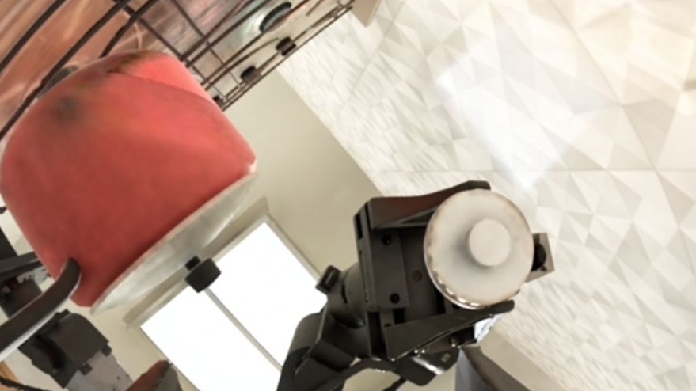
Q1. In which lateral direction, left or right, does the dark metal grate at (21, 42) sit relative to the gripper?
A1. Left for the dark metal grate at (21, 42).

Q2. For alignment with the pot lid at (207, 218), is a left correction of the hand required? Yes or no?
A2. Yes

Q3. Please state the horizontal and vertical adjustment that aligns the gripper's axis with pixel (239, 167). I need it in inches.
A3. To line the gripper up with pixel (239, 167) in its own frame, it should move 1.9 in left and 0.7 in down.

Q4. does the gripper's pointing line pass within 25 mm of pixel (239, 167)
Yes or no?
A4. No

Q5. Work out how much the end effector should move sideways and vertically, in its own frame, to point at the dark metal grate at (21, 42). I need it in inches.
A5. It's 7.1 in left and 3.3 in up.

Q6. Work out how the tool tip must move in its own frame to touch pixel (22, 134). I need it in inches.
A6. It's 7.3 in left, 1.0 in up and 5.5 in forward in the gripper's frame.

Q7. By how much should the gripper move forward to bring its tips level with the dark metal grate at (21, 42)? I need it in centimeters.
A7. Still 14.9 cm.

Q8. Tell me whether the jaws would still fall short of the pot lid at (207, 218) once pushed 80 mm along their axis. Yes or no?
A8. Yes

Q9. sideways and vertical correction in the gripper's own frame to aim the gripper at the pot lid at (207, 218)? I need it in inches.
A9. Shift 2.6 in left and 1.6 in down.

